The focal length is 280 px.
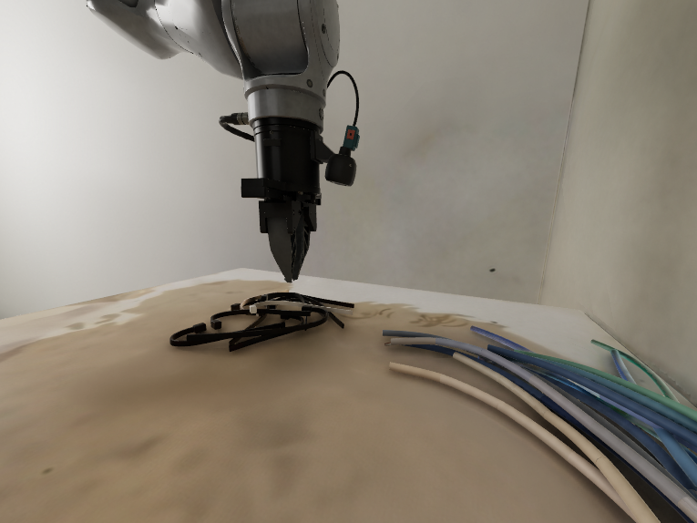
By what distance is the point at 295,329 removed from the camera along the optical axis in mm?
269

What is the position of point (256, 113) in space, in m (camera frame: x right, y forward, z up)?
(-0.086, 0.274, 0.137)

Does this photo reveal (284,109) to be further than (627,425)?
Yes

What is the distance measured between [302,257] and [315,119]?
145mm

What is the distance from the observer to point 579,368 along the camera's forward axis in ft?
0.638

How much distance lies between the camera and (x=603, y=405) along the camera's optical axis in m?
0.168

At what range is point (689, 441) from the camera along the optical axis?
127 millimetres

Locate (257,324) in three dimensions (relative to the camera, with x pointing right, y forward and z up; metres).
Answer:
(-0.096, 0.295, -0.071)

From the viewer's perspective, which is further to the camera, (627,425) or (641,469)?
(627,425)

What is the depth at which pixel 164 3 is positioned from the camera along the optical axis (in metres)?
0.343

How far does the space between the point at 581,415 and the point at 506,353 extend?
0.071 meters

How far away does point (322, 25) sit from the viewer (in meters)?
0.258

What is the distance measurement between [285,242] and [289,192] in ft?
0.167

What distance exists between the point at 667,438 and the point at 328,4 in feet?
1.279

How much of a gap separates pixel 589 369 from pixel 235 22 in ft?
1.335

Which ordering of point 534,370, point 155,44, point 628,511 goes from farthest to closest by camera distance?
point 155,44
point 534,370
point 628,511

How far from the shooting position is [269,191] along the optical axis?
0.833ft

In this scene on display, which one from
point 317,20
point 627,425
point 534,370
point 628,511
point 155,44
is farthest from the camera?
point 155,44

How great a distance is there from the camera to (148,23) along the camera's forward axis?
0.390 metres

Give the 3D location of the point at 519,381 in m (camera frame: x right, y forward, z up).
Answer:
(0.121, 0.189, -0.087)

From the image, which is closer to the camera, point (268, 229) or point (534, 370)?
point (534, 370)

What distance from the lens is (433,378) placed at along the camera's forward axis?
0.198 m

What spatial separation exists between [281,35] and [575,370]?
0.363 m
